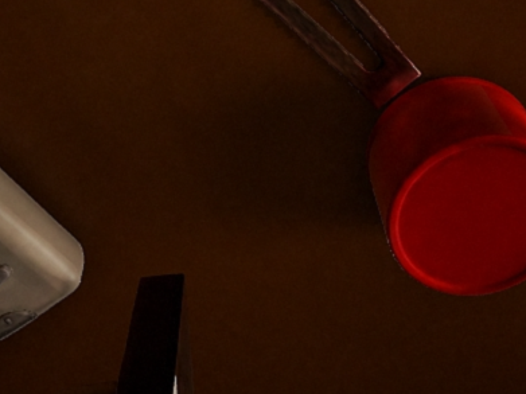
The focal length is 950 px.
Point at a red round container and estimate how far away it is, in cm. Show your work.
Location: (497, 187)
Edges: (402, 94), (521, 281)
Span in pixels = sqrt((521 - 402)**2 + (281 - 94)**2) = 222 px
Actual span ~ 6.0 cm
Depth = focal length * actual span / span in pixels = 950 * 6.0 / 222 = 25.7 cm
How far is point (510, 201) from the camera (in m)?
0.25
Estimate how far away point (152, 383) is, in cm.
12.0
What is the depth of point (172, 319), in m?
0.14
